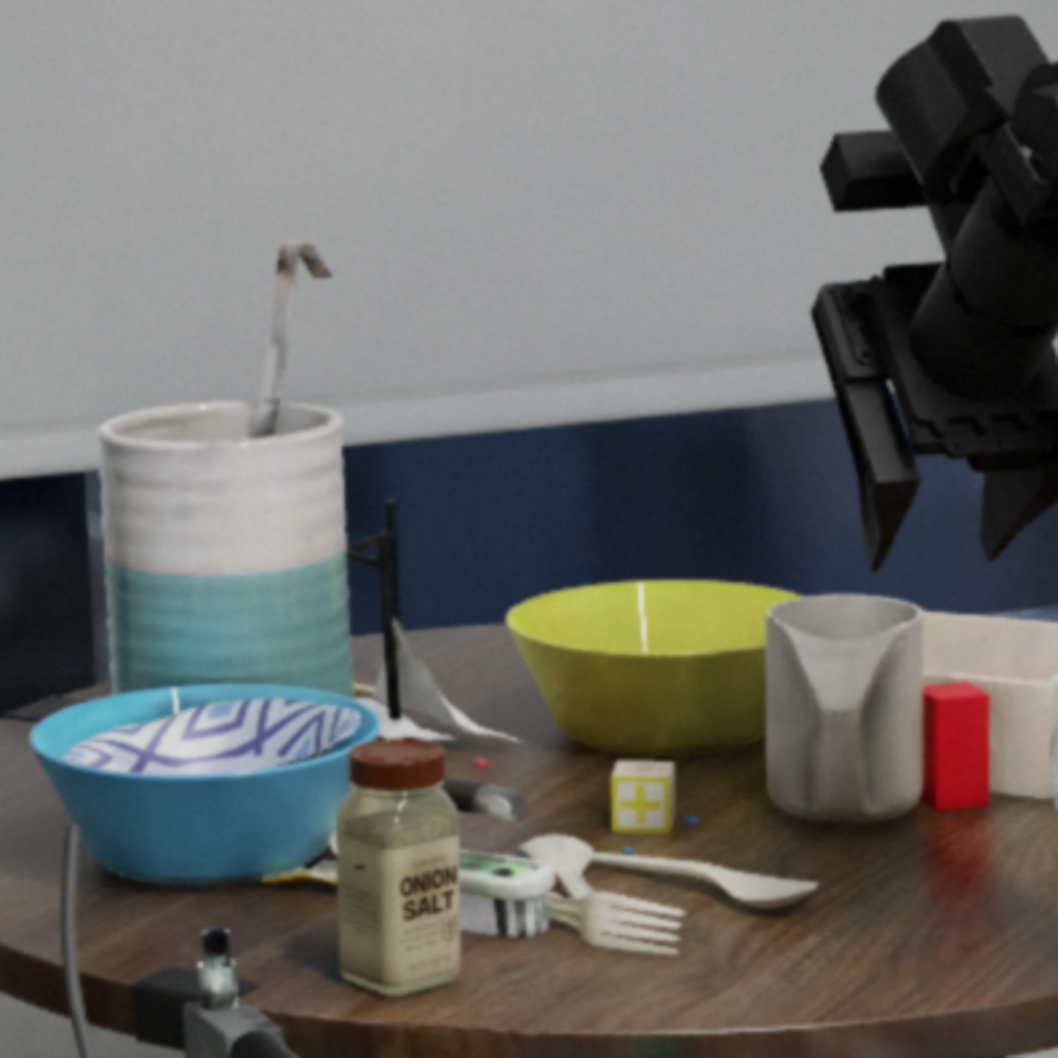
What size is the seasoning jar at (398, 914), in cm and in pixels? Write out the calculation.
True span: about 9.2 cm
Edges: (398, 790), (398, 996)
Span in pixels = 996 - 790 = 206 px
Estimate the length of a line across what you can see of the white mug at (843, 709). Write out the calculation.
True span: about 7.7 cm
Edges: (767, 709), (921, 709)
Span in pixels = 921 - 767 = 154 px
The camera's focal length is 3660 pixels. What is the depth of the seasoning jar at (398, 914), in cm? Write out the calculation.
Depth = focal length * true span / span in pixels = 3660 * 9.2 / 206 = 163.5 cm
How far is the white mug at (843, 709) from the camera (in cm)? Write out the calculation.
Depth = focal length * true span / span in pixels = 3660 * 7.7 / 154 = 183.0 cm
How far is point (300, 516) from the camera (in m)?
1.92
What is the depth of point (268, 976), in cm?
165.5
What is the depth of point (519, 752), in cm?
201.3
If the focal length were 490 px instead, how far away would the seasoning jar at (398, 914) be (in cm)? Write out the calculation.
Depth = focal length * true span / span in pixels = 490 * 9.2 / 206 = 21.9 cm
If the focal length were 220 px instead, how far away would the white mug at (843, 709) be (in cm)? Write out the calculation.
Depth = focal length * true span / span in pixels = 220 * 7.7 / 154 = 11.0 cm
